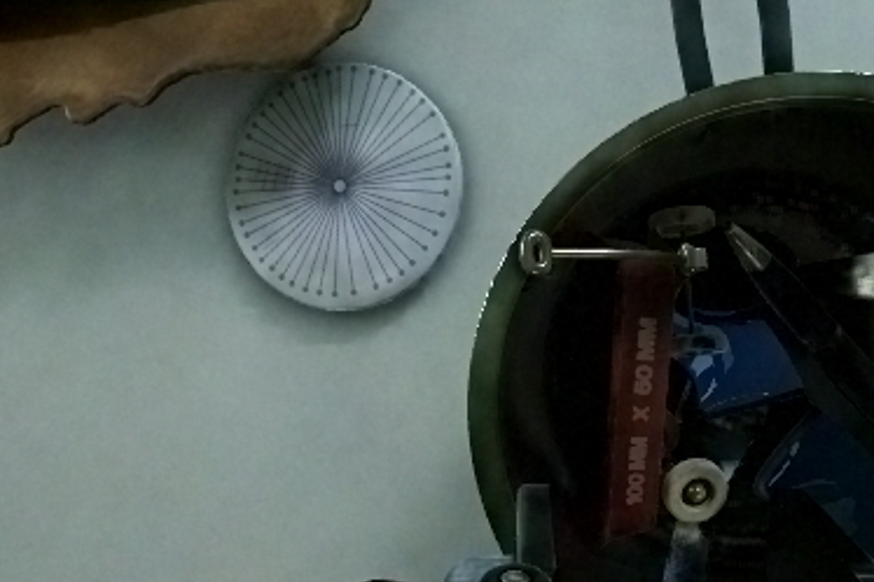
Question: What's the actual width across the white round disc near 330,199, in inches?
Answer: 4.0 inches or so.

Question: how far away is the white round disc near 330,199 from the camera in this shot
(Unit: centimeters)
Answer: 30.8 centimeters, roughly.

